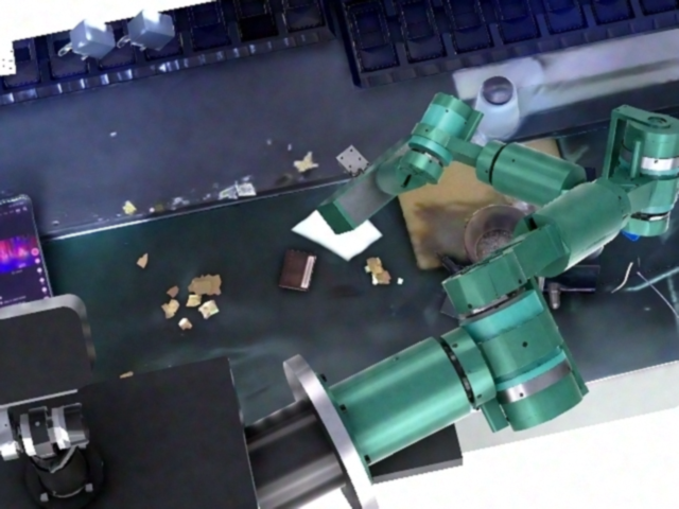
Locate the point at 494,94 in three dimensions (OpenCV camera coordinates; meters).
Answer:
(0.203, -0.208, 2.516)

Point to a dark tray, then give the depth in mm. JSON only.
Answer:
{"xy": [625, 28], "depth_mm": 2630}

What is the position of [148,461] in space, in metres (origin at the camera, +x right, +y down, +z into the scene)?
(-0.168, 0.182, 1.695)

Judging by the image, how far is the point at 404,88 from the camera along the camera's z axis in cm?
261.6

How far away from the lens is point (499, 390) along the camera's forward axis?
1.80m

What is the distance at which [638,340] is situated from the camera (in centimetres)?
247.7

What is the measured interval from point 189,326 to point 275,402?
0.16 meters

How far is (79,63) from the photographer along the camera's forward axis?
103.97 inches

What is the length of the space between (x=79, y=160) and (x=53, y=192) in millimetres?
57

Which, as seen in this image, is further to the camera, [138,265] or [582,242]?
[138,265]

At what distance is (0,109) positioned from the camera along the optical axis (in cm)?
262.9

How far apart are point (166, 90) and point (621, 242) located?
2.128 ft

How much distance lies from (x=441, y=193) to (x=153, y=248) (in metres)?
0.39

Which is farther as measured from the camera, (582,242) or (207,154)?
(207,154)

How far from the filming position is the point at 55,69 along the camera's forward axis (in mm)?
2638

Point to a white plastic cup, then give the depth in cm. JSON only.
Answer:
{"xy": [502, 98], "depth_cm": 251.5}

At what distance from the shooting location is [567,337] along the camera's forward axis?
8.147 feet

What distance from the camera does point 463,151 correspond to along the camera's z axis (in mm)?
2205

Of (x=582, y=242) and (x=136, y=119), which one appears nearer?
(x=582, y=242)
